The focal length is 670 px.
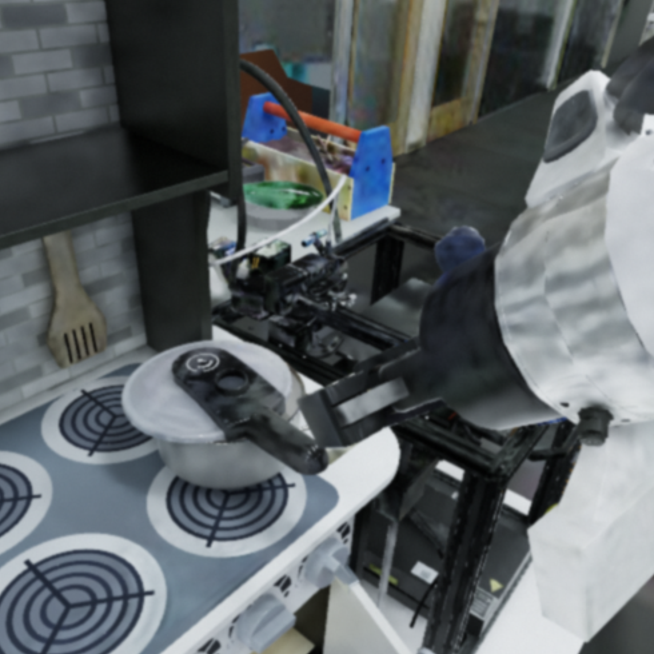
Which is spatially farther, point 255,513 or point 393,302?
point 393,302

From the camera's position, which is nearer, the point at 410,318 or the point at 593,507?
the point at 593,507

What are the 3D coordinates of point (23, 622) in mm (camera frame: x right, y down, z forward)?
(-186, 181, 402)

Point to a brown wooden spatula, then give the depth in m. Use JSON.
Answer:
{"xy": [83, 315], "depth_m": 0.578}

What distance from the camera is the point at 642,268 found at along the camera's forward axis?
0.18 meters

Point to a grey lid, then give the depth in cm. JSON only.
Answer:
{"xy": [203, 382], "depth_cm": 49.1}

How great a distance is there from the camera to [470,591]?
0.69 metres

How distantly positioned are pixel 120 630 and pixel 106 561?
56mm

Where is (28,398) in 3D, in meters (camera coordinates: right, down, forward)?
(-0.257, 0.062, 0.582)

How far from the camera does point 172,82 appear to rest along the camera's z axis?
1.613ft

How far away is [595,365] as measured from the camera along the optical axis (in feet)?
0.65

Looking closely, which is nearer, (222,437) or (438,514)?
(222,437)

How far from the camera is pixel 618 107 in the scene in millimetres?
215

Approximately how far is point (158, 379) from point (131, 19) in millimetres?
256

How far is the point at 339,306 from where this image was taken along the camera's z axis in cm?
76.5

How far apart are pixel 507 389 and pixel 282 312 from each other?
0.53m

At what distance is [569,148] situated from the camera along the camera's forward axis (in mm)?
239

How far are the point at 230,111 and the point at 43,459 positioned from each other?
0.30m

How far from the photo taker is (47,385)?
0.59 meters
